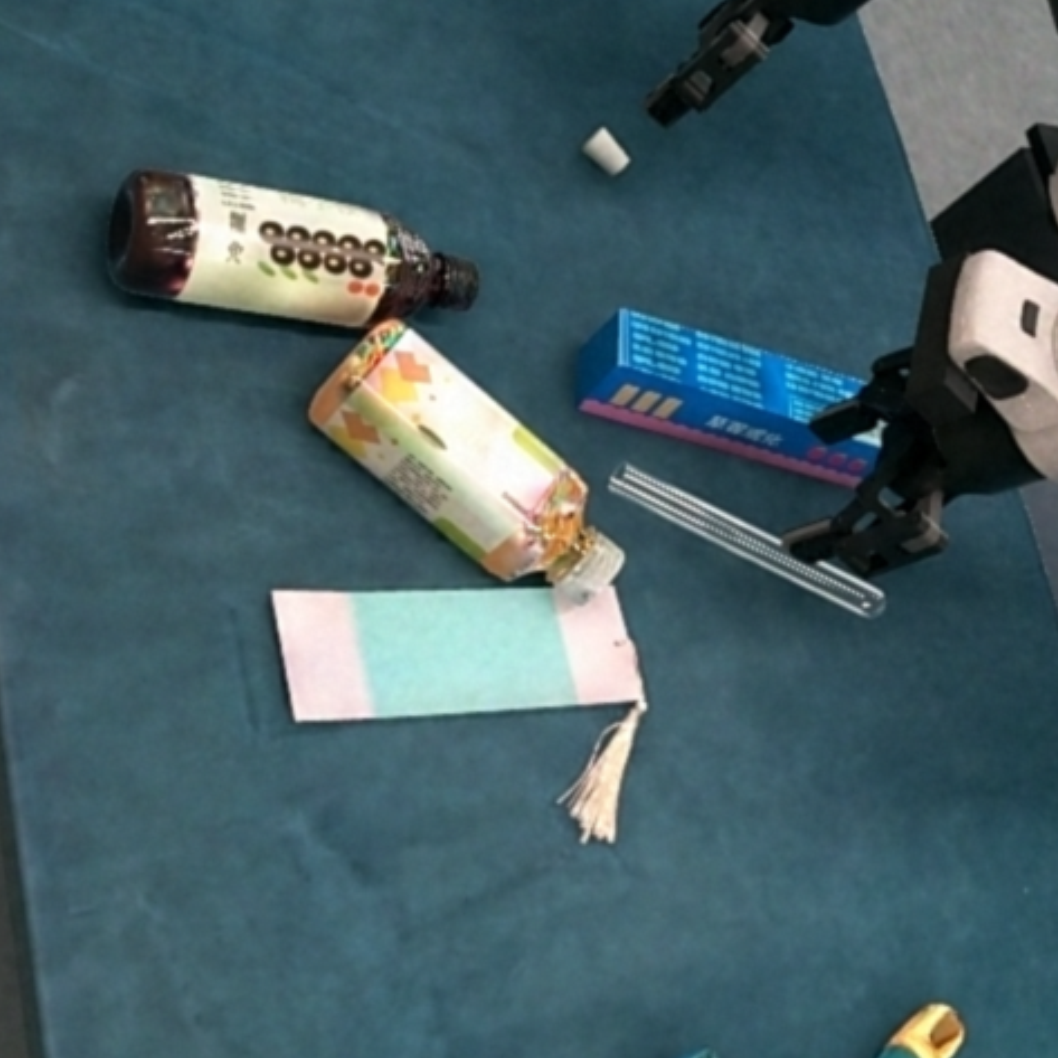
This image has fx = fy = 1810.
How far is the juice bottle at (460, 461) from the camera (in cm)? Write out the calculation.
Physical span ≈ 7.2 cm
Edges: (418, 511), (505, 410)
Span in the image = √((505 - 418)² + (511 - 410)²) = 133 px
Depth = focal length · physical span / span in the image = 1810 · 7.2 / 133 = 98.0 cm
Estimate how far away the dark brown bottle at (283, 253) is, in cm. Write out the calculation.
Physical span ≈ 18.3 cm
Edges: (107, 224), (449, 281)
Span in the image = √((449 - 107)² + (281 - 224)²) = 347 px
Depth = focal length · physical span / span in the image = 1810 · 18.3 / 347 = 95.5 cm
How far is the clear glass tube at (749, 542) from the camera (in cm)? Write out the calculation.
Physical span ≈ 19.3 cm
Edges: (613, 474), (883, 609)
Span in the image = √((883 - 613)² + (609 - 474)²) = 302 px
Depth = focal length · physical span / span in the image = 1810 · 19.3 / 302 = 115.7 cm
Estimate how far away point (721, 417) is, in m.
1.104
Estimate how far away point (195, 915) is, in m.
0.830
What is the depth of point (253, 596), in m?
0.915
